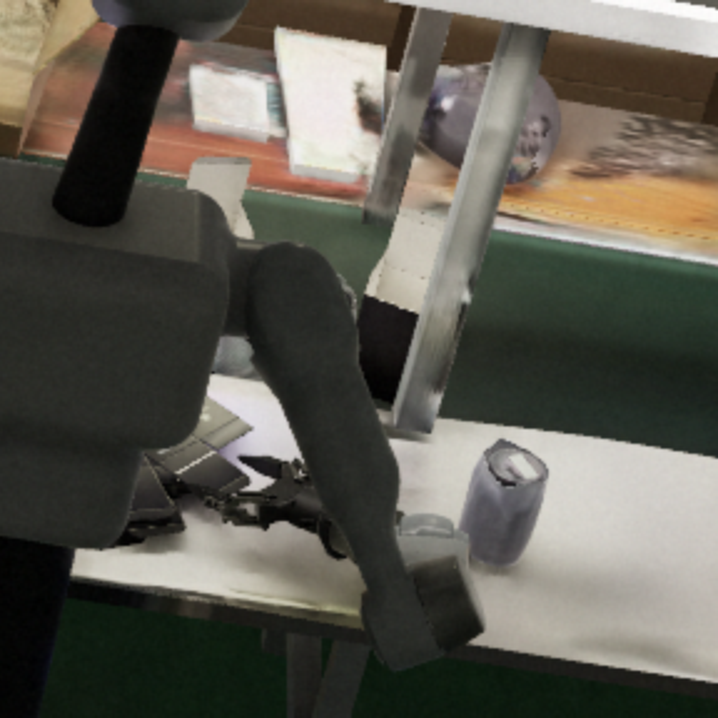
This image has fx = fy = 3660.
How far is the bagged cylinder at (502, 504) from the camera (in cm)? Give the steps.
True span ~ 14.0 cm
Edges: (486, 563), (518, 446)
Apparent span = sqrt((518 - 486)**2 + (563 - 446)**2) = 121 px
Distance from the camera = focal length * true span / apparent span = 3660 * 14.0 / 121 = 423.5 cm
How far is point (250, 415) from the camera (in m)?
4.388
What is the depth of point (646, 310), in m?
4.758
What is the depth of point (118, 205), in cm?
361.6
